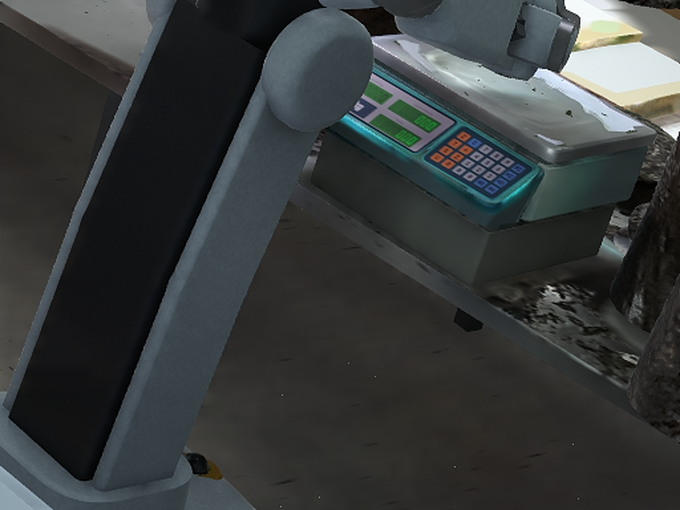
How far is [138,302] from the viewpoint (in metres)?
2.913

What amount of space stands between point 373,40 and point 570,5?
36.91 inches

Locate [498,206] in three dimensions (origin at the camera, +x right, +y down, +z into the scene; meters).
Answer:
(0.191, -0.058, 3.019)

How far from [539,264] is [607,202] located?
0.398 feet

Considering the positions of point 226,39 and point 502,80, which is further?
point 502,80

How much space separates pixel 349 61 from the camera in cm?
283.3

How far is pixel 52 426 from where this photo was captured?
3.012 m

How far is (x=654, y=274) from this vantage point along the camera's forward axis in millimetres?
3105

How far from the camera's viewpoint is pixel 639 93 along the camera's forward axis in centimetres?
383.0

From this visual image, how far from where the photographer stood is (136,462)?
2988 mm

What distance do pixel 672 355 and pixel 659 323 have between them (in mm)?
61

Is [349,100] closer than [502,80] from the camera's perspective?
Yes

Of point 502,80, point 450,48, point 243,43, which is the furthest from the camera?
point 502,80

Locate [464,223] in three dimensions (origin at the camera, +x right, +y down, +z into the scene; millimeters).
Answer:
(153, -38, 3083)

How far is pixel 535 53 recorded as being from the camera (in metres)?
2.654

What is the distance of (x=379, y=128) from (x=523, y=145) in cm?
18.6

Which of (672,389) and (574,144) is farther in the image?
(574,144)

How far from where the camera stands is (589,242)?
10.707 ft

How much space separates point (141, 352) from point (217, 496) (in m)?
0.333

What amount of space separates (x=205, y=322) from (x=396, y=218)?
334 mm

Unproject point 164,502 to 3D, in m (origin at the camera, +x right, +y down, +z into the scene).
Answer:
(-0.213, 0.300, 3.035)

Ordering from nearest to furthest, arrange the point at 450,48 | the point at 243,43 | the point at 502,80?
1. the point at 450,48
2. the point at 243,43
3. the point at 502,80

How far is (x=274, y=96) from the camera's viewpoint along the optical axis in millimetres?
2806
